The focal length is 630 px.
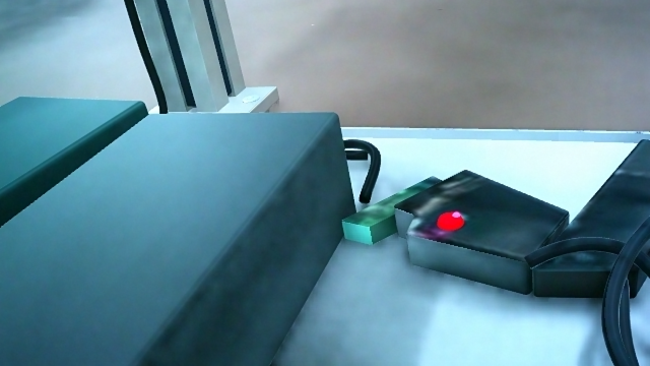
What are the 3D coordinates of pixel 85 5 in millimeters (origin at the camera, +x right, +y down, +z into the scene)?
(-333, -247, 879)

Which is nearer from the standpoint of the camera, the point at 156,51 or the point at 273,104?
the point at 156,51

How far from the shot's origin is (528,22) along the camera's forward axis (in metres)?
0.481

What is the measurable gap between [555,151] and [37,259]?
239 mm

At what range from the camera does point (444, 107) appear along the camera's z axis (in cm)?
37.7

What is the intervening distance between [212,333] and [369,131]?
20.9 cm

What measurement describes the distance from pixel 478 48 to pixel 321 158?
24.3 cm

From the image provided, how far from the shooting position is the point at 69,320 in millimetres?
177

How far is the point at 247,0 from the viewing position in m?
0.722

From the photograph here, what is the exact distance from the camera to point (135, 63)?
0.580 metres

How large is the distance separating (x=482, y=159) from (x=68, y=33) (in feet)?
1.951

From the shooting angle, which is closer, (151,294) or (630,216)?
(151,294)

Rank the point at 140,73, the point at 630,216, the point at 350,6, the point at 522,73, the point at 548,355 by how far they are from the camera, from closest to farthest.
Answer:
the point at 548,355 → the point at 630,216 → the point at 522,73 → the point at 140,73 → the point at 350,6

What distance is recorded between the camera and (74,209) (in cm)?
23.5

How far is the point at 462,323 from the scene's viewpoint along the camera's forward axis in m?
0.225

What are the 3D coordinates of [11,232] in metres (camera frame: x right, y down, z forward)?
(-0.114, 0.018, 0.229)

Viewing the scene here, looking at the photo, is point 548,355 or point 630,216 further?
point 630,216

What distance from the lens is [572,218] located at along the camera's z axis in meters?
0.266

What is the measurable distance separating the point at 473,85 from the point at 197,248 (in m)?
0.254

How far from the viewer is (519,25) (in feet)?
1.570

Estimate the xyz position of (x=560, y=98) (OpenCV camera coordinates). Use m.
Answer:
(0.134, -0.048, 0.360)

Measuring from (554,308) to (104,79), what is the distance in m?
0.451

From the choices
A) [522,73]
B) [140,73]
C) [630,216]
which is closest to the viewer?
[630,216]
